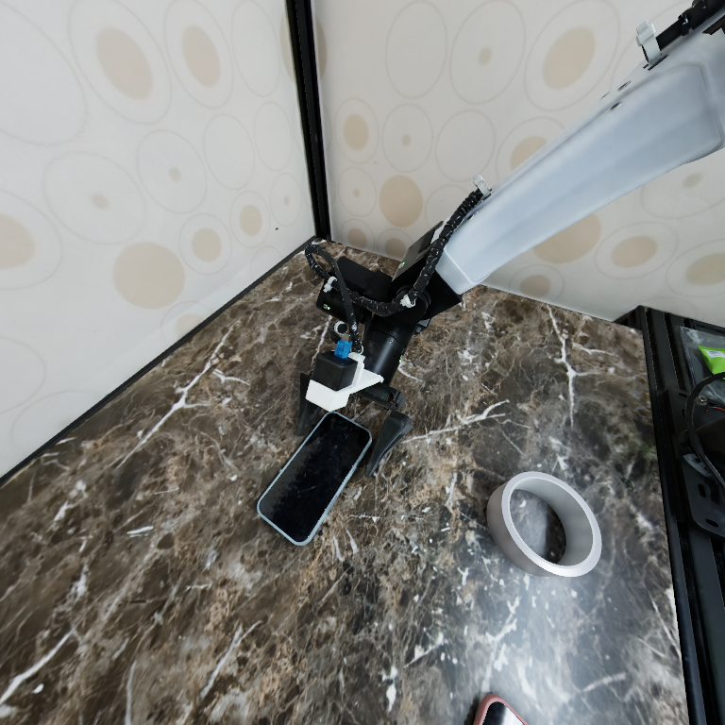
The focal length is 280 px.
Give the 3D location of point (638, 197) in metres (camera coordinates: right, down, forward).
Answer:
(0.441, -0.263, 0.441)

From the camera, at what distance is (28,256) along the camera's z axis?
319 millimetres

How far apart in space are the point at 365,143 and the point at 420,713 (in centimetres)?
82.0

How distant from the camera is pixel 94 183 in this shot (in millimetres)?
344

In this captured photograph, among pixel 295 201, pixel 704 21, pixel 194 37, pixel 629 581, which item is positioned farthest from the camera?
pixel 295 201

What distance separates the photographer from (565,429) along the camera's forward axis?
1.244 ft

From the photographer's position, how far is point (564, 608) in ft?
0.872

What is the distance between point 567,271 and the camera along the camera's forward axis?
0.560 metres

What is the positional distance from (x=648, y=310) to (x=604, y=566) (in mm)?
508

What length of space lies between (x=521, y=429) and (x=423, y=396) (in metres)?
0.138

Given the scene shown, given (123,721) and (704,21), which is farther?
(123,721)

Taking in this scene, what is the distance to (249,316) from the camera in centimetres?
52.1

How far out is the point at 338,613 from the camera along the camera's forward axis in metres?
0.264

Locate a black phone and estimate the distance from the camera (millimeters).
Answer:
(320, 484), 325 millimeters

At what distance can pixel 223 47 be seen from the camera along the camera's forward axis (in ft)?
1.332

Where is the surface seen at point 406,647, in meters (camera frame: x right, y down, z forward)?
(0.040, 0.258, 0.250)

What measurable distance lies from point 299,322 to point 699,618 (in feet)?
1.962

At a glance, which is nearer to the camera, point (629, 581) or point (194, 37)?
point (629, 581)
